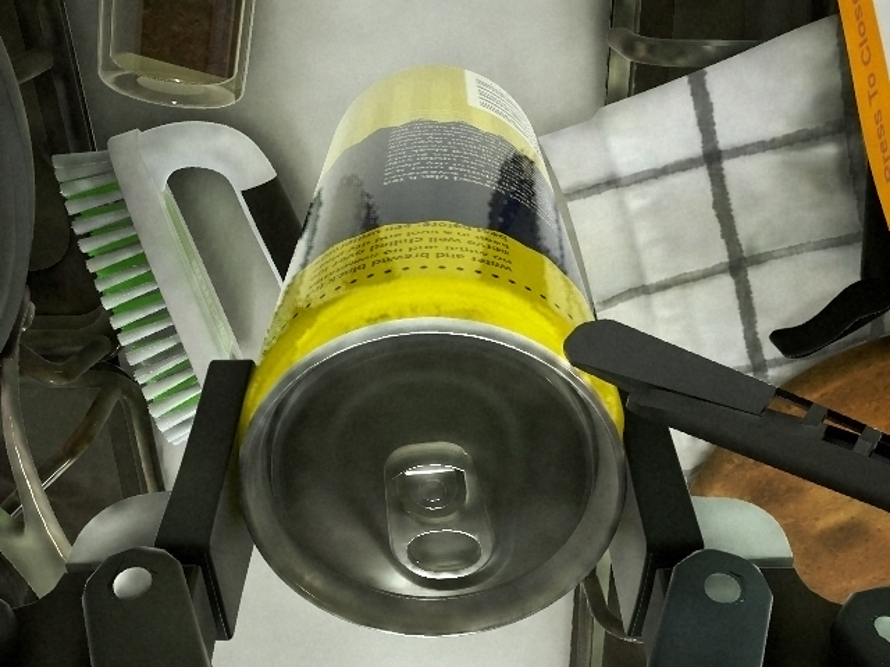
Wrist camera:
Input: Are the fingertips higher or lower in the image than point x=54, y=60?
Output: The fingertips are lower in the image.
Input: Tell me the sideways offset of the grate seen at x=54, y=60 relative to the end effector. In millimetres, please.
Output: From here, 120 millimetres to the left.
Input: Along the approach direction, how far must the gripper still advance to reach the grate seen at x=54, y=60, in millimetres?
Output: Around 166 millimetres to go.
